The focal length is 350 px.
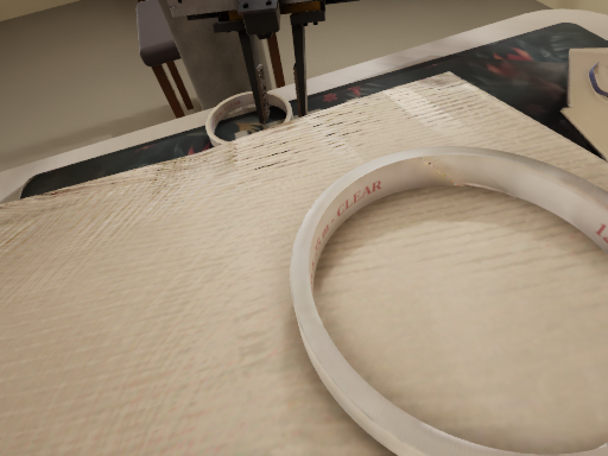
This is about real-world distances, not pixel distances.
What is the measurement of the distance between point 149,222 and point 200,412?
6.9 cm

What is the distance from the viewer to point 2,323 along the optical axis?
99 millimetres

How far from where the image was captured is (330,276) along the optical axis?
9.3cm

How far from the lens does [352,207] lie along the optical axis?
0.349 feet

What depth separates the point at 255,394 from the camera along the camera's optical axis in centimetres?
7.4

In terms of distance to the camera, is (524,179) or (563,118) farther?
(563,118)

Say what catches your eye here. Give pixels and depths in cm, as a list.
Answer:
- white tape roll (226, 109): 35.8 cm

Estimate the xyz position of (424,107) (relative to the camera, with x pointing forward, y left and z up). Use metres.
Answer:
(0.145, -0.050, 0.050)

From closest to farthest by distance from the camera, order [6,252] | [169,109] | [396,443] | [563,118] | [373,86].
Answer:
[396,443] < [6,252] < [563,118] < [373,86] < [169,109]

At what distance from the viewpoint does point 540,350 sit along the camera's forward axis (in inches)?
2.93

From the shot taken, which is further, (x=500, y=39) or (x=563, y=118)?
(x=500, y=39)

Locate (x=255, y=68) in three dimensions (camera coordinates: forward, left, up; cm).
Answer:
(30.3, 4.2, 13.8)

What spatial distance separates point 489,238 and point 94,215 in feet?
0.43

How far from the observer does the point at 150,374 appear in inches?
3.21

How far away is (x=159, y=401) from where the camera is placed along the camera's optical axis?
7.7 cm

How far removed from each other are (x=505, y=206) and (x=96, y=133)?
194.0 centimetres

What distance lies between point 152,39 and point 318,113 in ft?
3.89

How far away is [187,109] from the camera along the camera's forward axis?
169.7 cm
